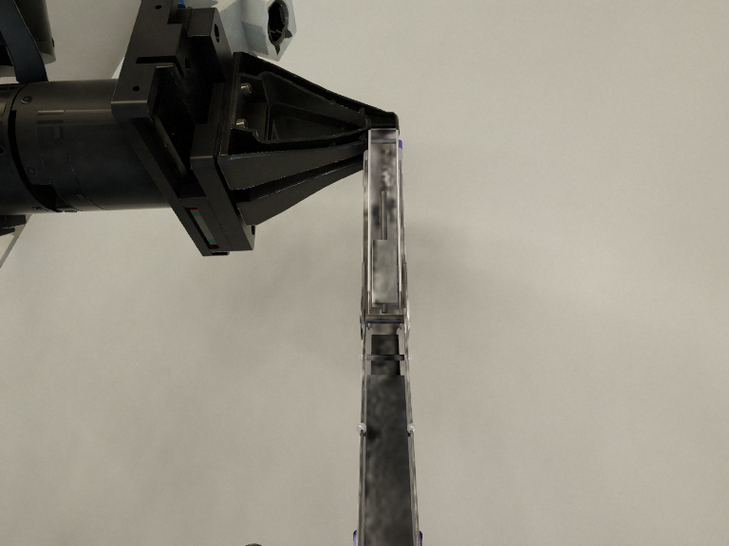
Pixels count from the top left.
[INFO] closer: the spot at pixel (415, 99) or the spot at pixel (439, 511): the spot at pixel (439, 511)
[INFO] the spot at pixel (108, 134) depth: 0.191 m
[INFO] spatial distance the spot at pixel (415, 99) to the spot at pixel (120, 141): 0.186 m
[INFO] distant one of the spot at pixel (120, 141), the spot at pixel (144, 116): the spot at pixel (120, 141)
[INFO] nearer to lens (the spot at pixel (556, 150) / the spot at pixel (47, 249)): the spot at pixel (556, 150)
